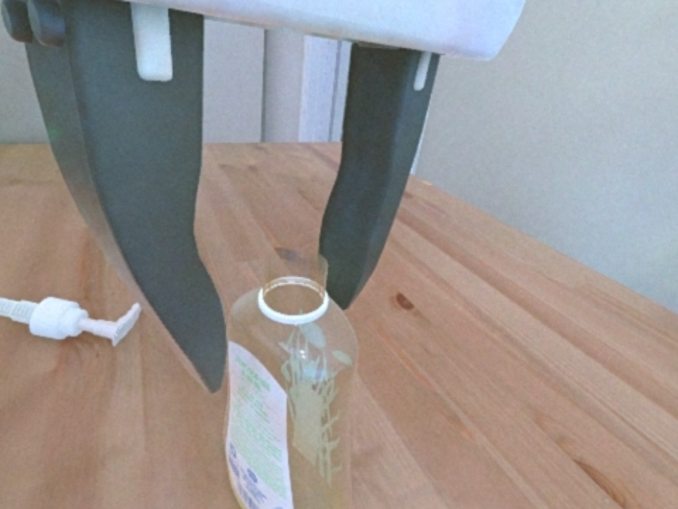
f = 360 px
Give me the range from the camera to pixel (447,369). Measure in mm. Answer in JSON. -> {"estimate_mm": 286}
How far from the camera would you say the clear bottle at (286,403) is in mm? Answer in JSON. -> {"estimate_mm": 123}
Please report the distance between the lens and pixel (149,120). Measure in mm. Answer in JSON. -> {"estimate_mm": 60}
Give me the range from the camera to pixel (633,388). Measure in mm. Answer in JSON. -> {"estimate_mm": 292}
